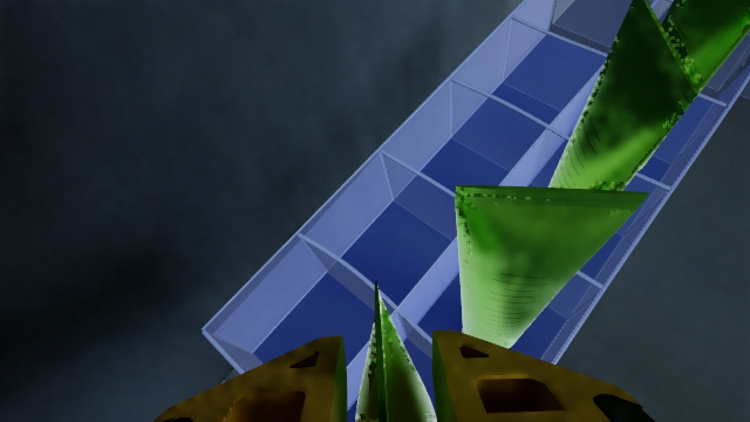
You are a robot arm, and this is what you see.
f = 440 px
Q1. distance gripper fingertips→the green tube at (x=642, y=109) (meters)? Just the number.
A1. 0.109

Q2. How far does the hand need to go straight ahead to be even with the spot at pixel (x=141, y=283) (meters)? Just the number.
A2. 0.058

Q3. Can you tell which is nearer the fingertips, the spot at pixel (x=82, y=52) or the spot at pixel (x=183, y=318)?
A3. spot at pixel (x=82, y=52)

